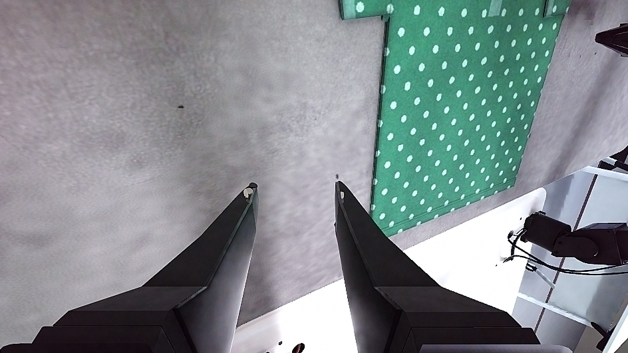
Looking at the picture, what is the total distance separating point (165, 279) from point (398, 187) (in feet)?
1.188

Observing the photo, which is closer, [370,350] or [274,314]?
[370,350]

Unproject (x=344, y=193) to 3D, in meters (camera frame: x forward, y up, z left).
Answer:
(0.125, -0.006, -0.012)

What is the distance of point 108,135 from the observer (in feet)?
0.758

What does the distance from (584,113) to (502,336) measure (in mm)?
754

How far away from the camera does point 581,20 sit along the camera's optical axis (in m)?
0.506

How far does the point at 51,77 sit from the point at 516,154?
60.0 cm

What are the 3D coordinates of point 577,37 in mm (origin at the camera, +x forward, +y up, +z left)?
(517, 214, -405)

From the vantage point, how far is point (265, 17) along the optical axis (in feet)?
0.848

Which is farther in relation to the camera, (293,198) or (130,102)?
(293,198)

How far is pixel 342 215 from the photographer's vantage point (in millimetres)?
115

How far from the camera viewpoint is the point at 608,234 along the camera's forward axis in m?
0.554

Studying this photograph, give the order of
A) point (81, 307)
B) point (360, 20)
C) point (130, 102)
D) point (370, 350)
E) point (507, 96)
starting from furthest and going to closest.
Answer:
point (507, 96) > point (360, 20) > point (130, 102) > point (370, 350) > point (81, 307)

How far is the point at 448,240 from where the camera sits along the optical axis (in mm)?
536

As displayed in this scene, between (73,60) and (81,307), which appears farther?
(73,60)

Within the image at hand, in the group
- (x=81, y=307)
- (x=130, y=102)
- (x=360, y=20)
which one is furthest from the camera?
(x=360, y=20)

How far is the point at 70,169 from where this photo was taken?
8.92 inches

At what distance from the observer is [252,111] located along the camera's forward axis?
0.282 metres

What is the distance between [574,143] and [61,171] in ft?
2.671

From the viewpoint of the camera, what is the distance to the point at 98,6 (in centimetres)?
20.2

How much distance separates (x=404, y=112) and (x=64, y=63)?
0.309m

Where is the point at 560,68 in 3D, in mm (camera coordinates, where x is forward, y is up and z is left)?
(526, 169, -386)

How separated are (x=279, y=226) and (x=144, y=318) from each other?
0.281 metres
